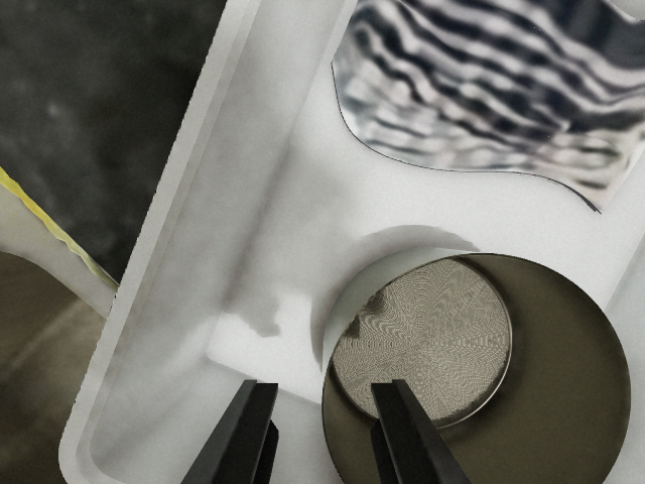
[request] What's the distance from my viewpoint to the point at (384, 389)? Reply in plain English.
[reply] The point at (384, 389) has a depth from the camera of 66 mm.
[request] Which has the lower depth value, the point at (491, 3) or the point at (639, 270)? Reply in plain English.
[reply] In this photo, of the point at (491, 3) and the point at (639, 270), the one closer to the camera is the point at (491, 3).
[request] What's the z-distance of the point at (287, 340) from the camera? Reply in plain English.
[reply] From where the picture was taken, the point at (287, 340) is about 118 mm away.
